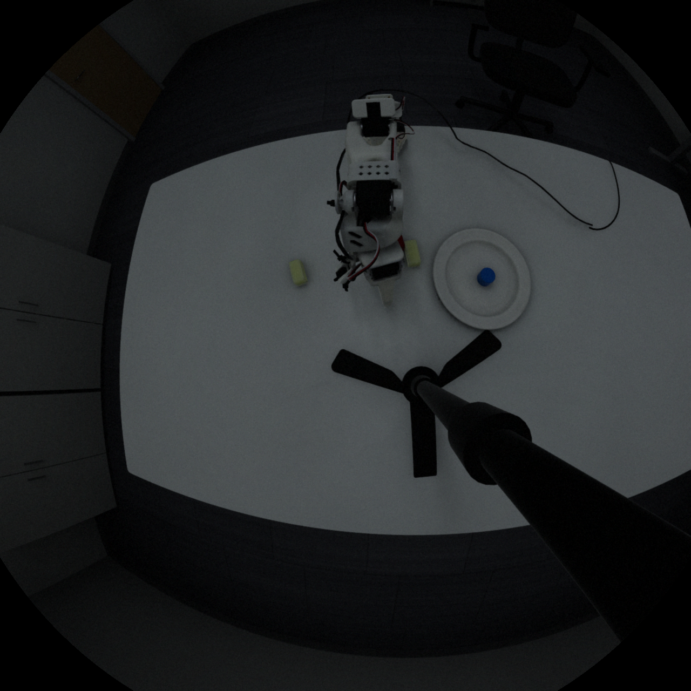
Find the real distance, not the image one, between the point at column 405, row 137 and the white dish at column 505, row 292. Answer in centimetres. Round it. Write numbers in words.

Thirty-five centimetres.

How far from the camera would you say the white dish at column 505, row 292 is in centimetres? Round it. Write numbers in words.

Forty centimetres.

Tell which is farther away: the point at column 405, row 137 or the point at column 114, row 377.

The point at column 114, row 377.

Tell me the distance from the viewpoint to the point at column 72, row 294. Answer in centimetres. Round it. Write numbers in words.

One hundred sixteen centimetres.

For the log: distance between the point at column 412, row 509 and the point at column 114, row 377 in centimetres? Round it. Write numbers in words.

One hundred ninety-seven centimetres.

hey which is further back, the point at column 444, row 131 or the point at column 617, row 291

The point at column 444, row 131.

